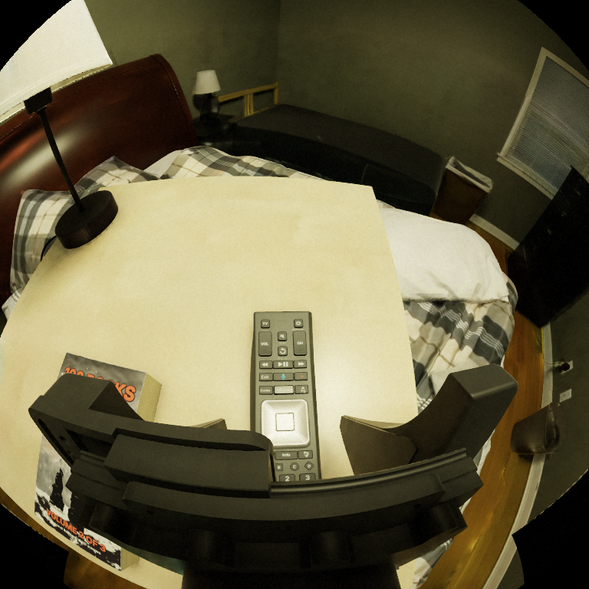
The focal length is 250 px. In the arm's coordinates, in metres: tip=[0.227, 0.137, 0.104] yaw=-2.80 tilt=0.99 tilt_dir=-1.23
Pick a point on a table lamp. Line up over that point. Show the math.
Table lamp: at (83, 215)
Spot straight below the gripper: (283, 426)
Gap right in the image ~ -0.314 m
Gap up in the image ~ 0.267 m
Image right, in the arm's axes = (cos(yaw), sin(yaw)) = (cos(-2.80), sin(-2.80)) = (-0.942, -0.335)
Image up, in the arm's axes = (-sin(yaw), cos(yaw)) = (0.335, -0.942)
Move = gap right * image right + gap up * image up = -0.314 * (-0.942, -0.335) + 0.267 * (0.335, -0.942) = (0.385, -0.146) m
Target = tip + move = (0.227, 0.137) + (0.385, -0.146) = (0.612, -0.009) m
Distance to move = sqrt(0.385**2 + (-0.146)**2) = 0.412 m
Already lined up (within 0.02 m)? 0.412 >= 0.02, so no
